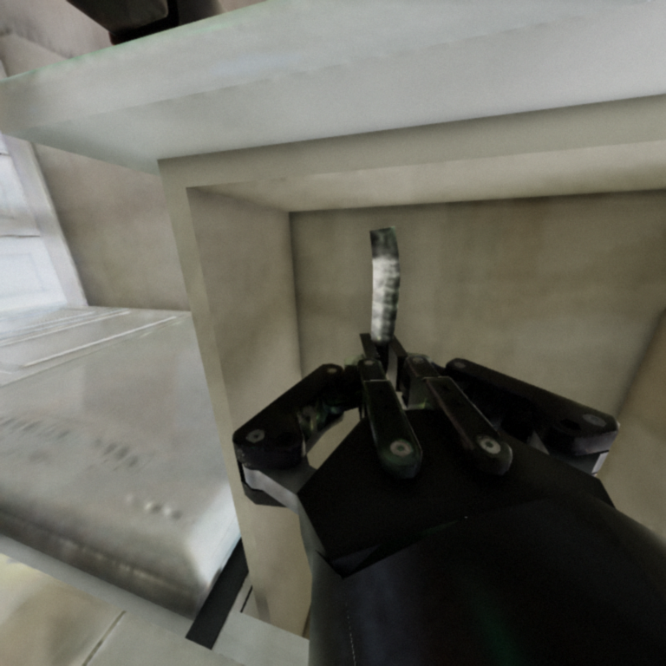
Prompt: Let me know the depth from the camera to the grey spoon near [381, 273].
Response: 0.14 meters

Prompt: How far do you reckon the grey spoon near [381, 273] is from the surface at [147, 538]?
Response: 0.30 meters

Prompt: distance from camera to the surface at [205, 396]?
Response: 0.42 meters

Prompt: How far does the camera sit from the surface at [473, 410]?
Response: 0.09 meters

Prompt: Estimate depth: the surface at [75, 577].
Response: 0.22 meters

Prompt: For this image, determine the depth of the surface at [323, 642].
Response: 0.04 meters

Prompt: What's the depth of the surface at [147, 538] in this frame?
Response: 0.22 meters

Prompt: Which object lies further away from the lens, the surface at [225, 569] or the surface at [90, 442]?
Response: the surface at [90, 442]

